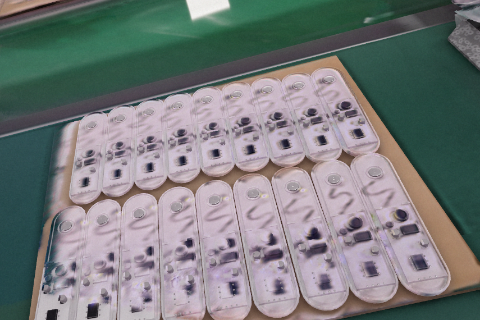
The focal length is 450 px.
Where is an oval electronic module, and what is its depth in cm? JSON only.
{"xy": [393, 213], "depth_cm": 37.2}
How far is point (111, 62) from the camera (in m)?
0.697
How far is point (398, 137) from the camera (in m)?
0.445
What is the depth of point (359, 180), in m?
0.407
